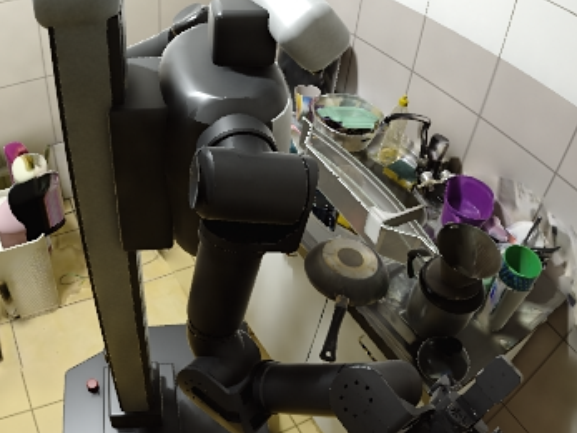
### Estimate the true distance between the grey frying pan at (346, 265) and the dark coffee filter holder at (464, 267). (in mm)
265 mm.

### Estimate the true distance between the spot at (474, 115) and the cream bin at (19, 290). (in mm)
1681 mm.

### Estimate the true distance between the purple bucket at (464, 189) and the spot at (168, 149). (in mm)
948 mm.

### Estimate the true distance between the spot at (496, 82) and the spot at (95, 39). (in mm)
1035 mm.

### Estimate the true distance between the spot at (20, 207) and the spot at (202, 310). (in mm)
1173 mm.

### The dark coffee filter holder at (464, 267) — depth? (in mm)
1040 mm.

